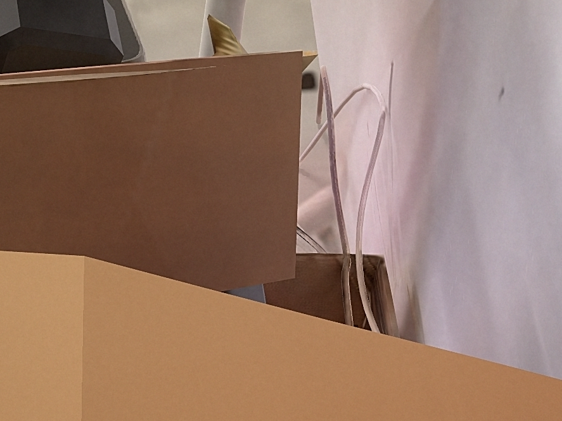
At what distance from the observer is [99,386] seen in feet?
1.26

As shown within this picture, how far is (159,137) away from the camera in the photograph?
70.6 cm

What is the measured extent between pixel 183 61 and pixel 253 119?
50mm

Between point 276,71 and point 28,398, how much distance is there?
358 mm

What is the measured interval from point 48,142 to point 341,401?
0.996ft

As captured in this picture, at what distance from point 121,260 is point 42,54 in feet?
0.35

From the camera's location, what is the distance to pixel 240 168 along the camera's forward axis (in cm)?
73.2

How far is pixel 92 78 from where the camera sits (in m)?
0.68

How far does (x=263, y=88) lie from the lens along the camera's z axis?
714 mm

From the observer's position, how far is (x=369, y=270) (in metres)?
1.49

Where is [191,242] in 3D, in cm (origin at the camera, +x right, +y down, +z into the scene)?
(-4.4, 1.6, 74.3)

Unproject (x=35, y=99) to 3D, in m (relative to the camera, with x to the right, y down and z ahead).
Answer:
(-0.109, -0.049, 0.675)

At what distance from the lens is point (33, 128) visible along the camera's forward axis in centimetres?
68.1

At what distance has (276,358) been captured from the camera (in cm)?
42.2

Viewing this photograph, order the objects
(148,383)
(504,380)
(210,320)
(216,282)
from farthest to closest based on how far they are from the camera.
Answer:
(216,282) → (504,380) → (210,320) → (148,383)

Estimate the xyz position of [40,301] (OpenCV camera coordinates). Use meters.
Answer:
(-0.063, 0.024, 0.399)

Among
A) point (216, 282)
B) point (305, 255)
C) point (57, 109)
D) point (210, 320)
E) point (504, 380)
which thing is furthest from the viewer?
point (305, 255)

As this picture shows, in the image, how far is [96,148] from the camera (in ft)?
2.29

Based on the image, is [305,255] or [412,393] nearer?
[412,393]

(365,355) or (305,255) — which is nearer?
(365,355)

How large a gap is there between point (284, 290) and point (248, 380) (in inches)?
42.70

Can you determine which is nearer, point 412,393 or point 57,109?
point 412,393

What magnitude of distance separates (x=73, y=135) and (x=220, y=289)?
12.2 centimetres
